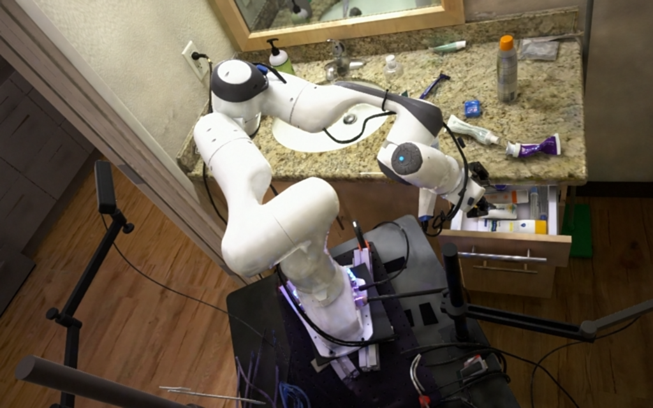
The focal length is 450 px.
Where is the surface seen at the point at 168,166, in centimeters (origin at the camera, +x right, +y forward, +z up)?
(-50.8, 144.0, 12.0)

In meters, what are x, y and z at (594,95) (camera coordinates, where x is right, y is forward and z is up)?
(0.908, 1.518, 0.367)

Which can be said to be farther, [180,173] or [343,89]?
[180,173]

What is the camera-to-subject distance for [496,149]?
1.177m

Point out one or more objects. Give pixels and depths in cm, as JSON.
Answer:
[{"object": "white toothpaste tube", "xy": [472, 131], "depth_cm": 119.9}, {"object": "grey cylindrical container", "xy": [509, 81], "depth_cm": 120.1}, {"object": "faucet", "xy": [343, 67], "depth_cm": 157.2}]

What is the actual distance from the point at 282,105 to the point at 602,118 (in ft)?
4.022

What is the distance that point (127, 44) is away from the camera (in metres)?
1.289

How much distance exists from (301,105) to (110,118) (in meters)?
0.636

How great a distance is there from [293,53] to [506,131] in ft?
2.823

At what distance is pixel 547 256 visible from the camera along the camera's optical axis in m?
1.081

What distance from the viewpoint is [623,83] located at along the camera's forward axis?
1451mm

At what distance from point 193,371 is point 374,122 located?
53.85 inches

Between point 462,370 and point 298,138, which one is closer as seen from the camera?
point 462,370

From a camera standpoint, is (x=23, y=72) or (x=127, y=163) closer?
(x=23, y=72)

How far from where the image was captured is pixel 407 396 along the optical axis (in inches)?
38.86

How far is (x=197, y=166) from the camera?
1.538 meters

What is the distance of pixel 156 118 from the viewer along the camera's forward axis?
1398 mm

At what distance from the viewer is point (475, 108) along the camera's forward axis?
4.141 ft
